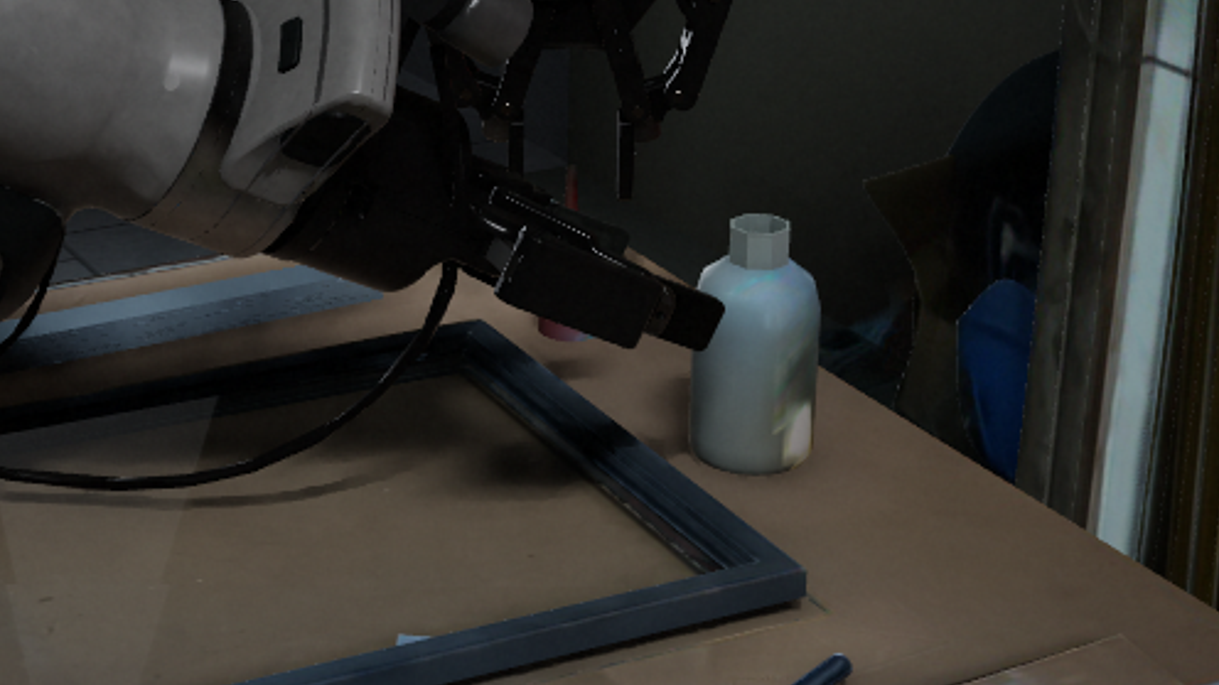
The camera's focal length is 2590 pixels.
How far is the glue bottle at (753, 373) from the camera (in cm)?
106.8
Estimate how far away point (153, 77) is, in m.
0.877
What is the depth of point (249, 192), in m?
0.899
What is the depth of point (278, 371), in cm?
113.4
